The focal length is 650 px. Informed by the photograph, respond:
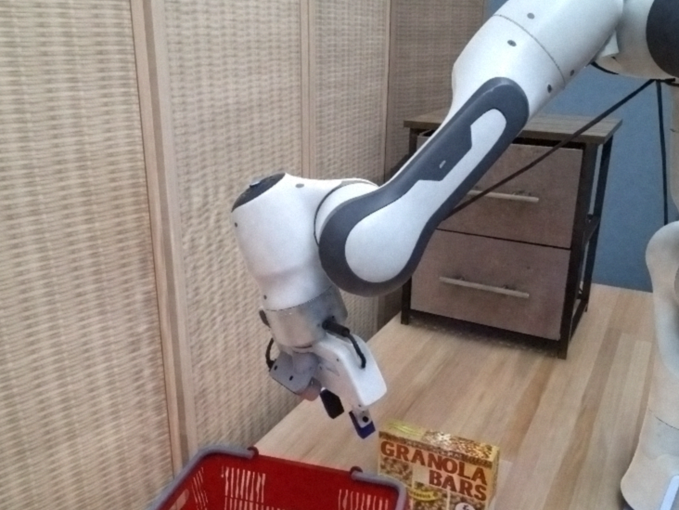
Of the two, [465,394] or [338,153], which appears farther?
[338,153]

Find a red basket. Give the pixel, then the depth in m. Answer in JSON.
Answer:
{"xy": [290, 481], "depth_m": 0.824}

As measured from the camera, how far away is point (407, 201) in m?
0.61

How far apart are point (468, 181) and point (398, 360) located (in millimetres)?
804

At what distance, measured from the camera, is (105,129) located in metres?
0.77

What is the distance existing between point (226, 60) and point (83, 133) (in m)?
0.26

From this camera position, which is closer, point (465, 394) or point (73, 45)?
point (73, 45)

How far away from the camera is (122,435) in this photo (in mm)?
886

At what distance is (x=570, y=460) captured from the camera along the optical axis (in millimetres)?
1056

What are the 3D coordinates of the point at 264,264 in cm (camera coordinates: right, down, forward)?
(-7.9, 1.0, 69.0)

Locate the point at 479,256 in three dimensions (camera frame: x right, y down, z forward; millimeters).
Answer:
(301, 4, 1404)

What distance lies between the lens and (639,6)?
657mm

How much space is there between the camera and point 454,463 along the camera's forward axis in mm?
889

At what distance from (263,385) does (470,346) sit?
0.50 meters

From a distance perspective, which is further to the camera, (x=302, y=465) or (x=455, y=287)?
(x=455, y=287)

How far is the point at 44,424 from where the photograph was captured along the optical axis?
800 millimetres

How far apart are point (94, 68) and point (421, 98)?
101.2cm

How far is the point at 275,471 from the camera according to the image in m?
0.83
